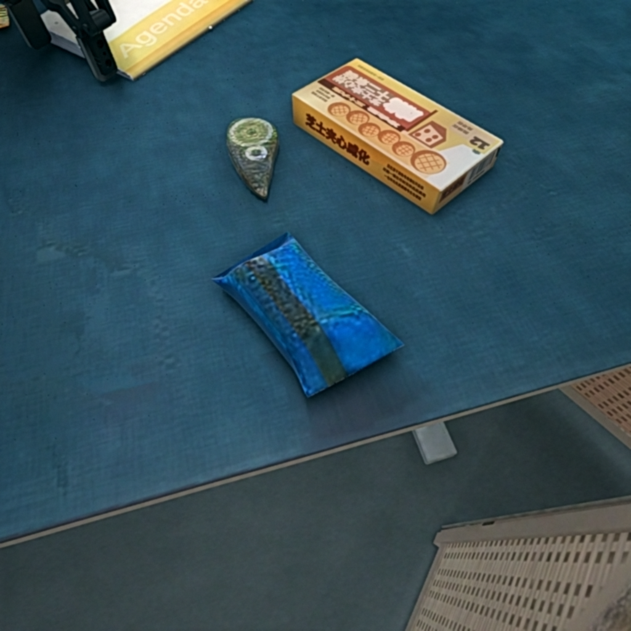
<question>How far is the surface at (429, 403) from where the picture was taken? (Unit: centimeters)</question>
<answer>23.4 centimeters</answer>
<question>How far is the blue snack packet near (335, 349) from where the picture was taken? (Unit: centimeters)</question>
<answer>21.9 centimeters</answer>
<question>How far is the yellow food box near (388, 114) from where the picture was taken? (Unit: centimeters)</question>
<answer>32.4 centimeters</answer>
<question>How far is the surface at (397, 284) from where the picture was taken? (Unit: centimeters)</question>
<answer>27.4 centimeters</answer>
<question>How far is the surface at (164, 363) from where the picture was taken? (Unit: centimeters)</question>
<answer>24.7 centimeters</answer>
